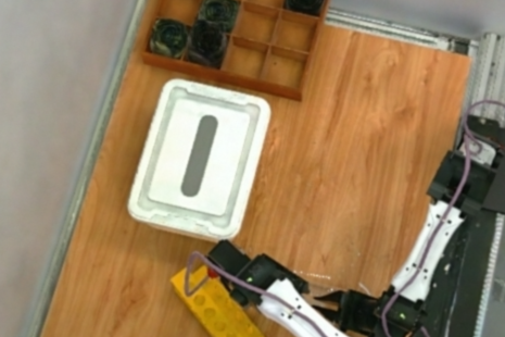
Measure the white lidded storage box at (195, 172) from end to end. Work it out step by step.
True size: about 29.0 cm
Edges: (180, 229), (218, 88)
Size in the image = sqrt((218 - 180)^2 + (229 - 88)^2) = 146 px
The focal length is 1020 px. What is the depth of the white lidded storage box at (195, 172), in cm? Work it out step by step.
Depth = focal length * true size / size in the image = 1020 * 29.0 / 146 = 202.6 cm
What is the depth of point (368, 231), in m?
2.070
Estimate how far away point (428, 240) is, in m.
1.691
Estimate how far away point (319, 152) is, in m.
2.113
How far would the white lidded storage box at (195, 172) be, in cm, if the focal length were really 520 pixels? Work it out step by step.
Depth = focal length * true size / size in the image = 520 * 29.0 / 146 = 103.3 cm
